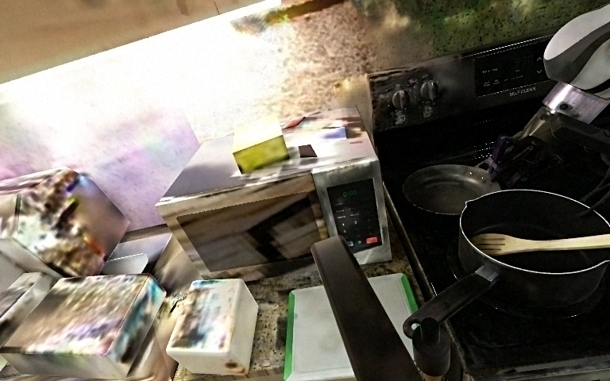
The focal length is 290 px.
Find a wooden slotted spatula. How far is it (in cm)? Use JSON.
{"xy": [511, 244], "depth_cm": 53.3}
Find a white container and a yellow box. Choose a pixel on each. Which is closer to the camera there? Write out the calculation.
White container: pixel (218, 346), depth ≈ 51.7 cm
Yellow box: pixel (264, 151), depth ≈ 61.5 cm
Compare the depths: 51.7 < 61.5
Answer: white container
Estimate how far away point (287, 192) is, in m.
0.581
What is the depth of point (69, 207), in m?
0.880
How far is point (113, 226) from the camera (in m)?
1.019
